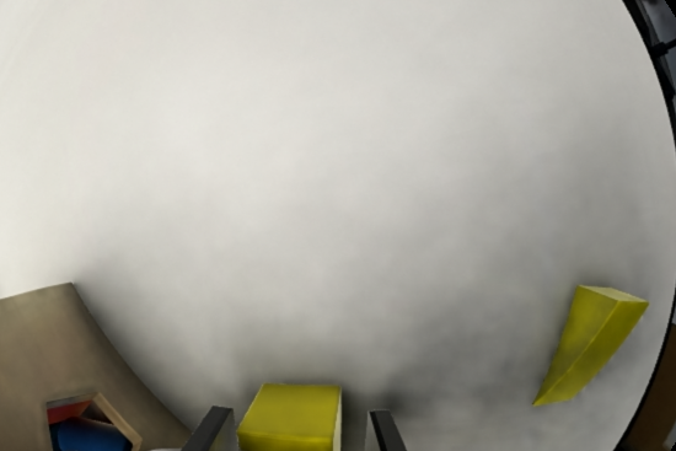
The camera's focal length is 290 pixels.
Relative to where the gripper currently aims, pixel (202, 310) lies 37 millimetres to the left and 41 millimetres up.
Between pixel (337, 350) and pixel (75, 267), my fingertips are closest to pixel (337, 350).
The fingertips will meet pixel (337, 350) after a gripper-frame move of 13 millimetres to the right, 28 millimetres up and 10 millimetres forward.
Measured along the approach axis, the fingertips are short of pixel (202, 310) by 13 millimetres.
